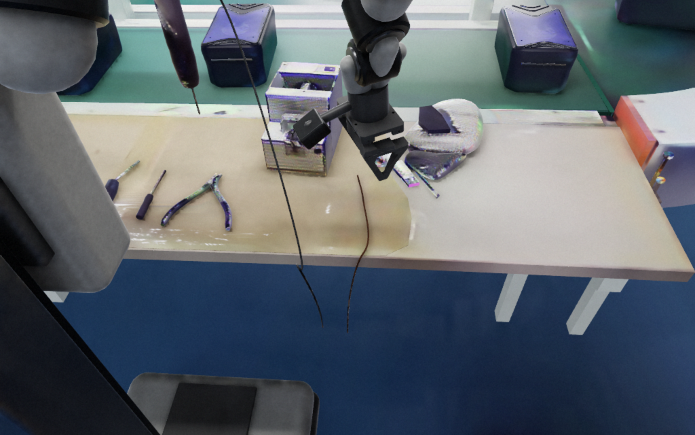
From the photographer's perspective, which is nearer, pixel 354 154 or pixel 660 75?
pixel 354 154

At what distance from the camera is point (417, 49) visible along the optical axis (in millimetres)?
1227

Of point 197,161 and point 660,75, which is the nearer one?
point 197,161

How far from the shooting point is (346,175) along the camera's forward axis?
35.14 inches

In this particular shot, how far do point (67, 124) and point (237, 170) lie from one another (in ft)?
1.501

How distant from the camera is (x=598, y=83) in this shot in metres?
1.094

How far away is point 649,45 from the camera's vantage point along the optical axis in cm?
121.6

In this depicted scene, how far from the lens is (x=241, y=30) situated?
1090mm

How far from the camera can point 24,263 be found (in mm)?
466

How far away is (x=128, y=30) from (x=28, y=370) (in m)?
1.154

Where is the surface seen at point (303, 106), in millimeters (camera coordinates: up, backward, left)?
(197, -849, 79)

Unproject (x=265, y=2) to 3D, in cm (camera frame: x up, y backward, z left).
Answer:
(65.8, -146.2, 25.1)

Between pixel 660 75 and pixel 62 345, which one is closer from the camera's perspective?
pixel 62 345

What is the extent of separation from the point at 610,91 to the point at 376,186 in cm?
61.7

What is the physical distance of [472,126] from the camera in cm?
92.2

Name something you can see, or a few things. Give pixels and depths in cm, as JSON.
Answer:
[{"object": "small whitish rectangular block", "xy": [410, 179], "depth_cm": 86.9}, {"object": "bag", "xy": [437, 124], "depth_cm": 89.6}, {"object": "hanging dark purple cylinder", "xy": [183, 71], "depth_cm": 72.3}, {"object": "black box", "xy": [547, 42], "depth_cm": 102.2}]

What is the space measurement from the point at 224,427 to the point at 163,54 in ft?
3.087

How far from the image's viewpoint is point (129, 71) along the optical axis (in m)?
1.184
